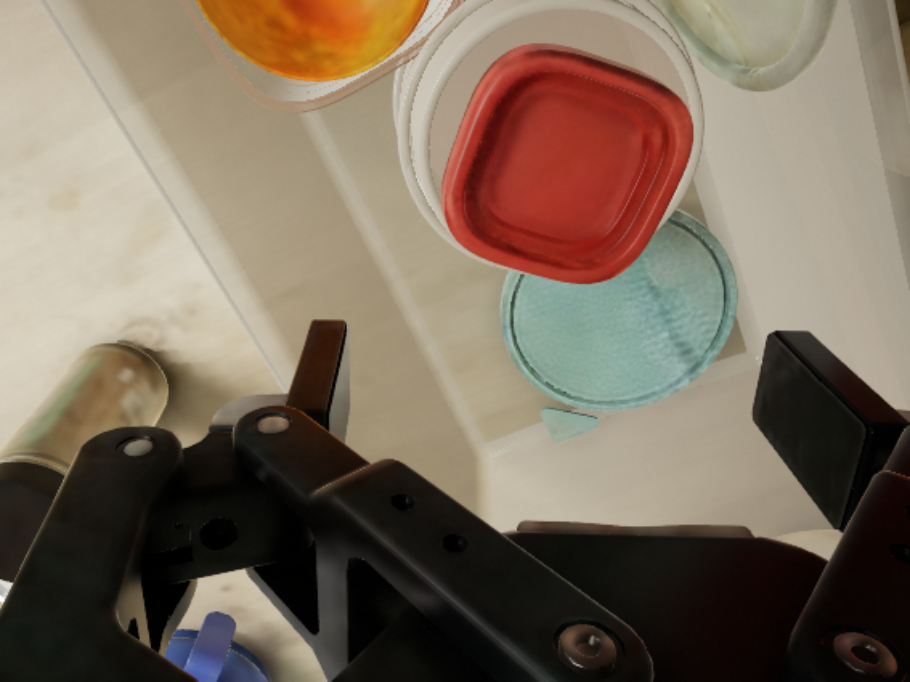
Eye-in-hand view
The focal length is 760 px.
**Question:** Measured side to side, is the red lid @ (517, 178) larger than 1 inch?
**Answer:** Yes

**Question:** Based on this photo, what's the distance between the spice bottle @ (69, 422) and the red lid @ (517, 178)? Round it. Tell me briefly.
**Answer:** Approximately 8 inches.

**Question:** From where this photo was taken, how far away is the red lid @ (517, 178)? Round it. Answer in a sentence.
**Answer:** It's about 9 inches away.

